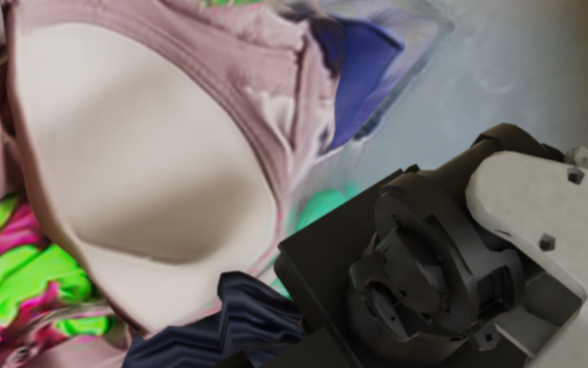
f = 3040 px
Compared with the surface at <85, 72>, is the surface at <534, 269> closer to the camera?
Yep
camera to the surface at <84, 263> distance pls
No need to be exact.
Approx. 1.6 metres
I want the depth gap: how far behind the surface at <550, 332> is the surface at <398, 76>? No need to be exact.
Approx. 0.4 metres
